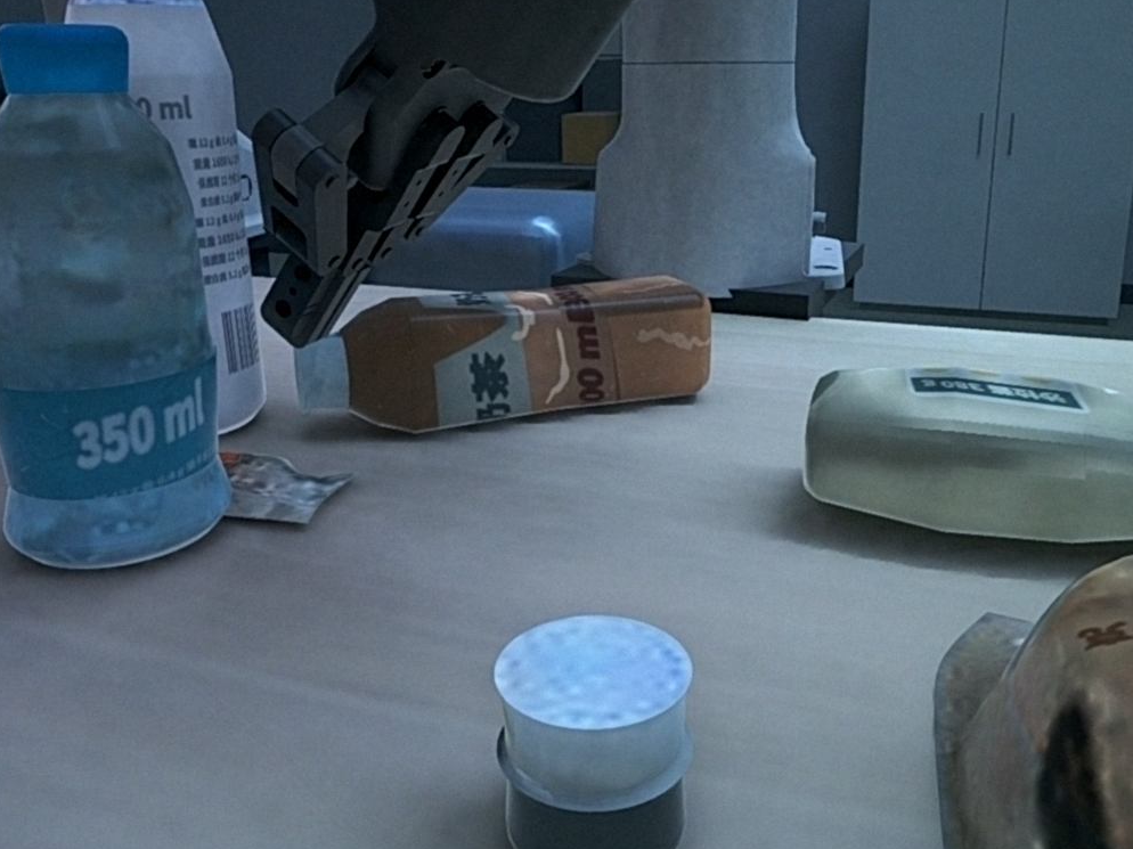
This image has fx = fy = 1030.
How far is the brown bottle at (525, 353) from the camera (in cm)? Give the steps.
Physical size: about 15.9 cm
Edges: (347, 370), (711, 337)
Size in the image = sqrt((711 - 347)^2 + (370 - 337)^2) = 365 px
Depth = focal length * physical size / size in the image = 1030 * 15.9 / 365 = 44.9 cm
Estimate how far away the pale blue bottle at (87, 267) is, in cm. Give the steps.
Physical size: about 13.9 cm
Edges: (69, 93), (120, 565)
Size in the image = sqrt((120 - 69)^2 + (565 - 93)^2) = 475 px
Depth = focal length * physical size / size in the image = 1030 * 13.9 / 475 = 30.1 cm
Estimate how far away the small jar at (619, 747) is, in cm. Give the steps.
Physical size: about 3.8 cm
Edges: (497, 749), (692, 746)
Size in the image = sqrt((692 - 497)^2 + (749 - 746)^2) = 195 px
Depth = focal length * physical size / size in the image = 1030 * 3.8 / 195 = 20.1 cm
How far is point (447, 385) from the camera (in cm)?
42.3
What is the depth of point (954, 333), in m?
0.589
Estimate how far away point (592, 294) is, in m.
0.456
